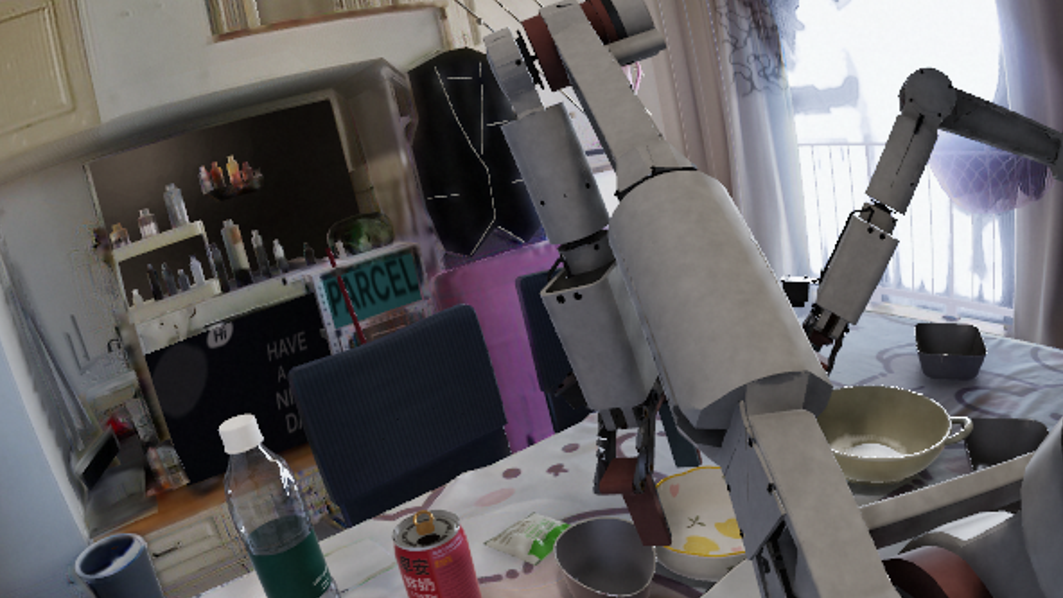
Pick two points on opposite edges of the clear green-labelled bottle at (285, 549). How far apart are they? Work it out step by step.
Physical size ≈ 6.0 cm
Edge pixels: (251, 563), (317, 538)
Apparent size = √((317 − 251)² + (563 − 538)²) = 71 px
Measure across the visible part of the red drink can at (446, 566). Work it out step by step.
Physical size ≈ 6.1 cm
Edge pixels: (402, 577), (472, 560)
Apparent size = √((472 − 402)² + (577 − 560)²) = 72 px
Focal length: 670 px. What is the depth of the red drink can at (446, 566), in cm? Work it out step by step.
Depth = focal length × physical size / apparent size = 670 × 6.1 / 72 = 56.8 cm
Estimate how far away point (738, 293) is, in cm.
19.8
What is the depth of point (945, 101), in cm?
40.9
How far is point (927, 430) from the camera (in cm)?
61.0
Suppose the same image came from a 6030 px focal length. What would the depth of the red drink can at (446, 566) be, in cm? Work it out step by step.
Depth = focal length × physical size / apparent size = 6030 × 6.1 / 72 = 510.9 cm
